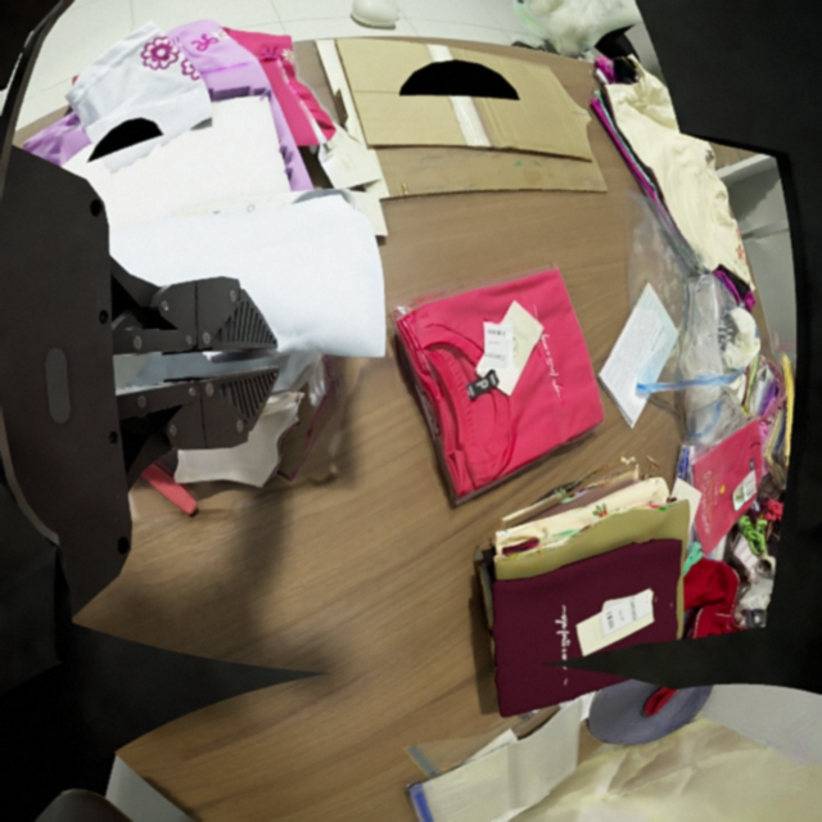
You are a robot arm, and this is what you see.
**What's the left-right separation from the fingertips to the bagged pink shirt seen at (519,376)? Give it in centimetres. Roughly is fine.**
right: 18

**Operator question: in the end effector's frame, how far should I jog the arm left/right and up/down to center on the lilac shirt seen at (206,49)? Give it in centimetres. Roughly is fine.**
left: 12, then up: 31

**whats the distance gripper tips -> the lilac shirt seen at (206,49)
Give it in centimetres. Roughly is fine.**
34

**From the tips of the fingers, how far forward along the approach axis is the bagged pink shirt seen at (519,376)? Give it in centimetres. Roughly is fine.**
23

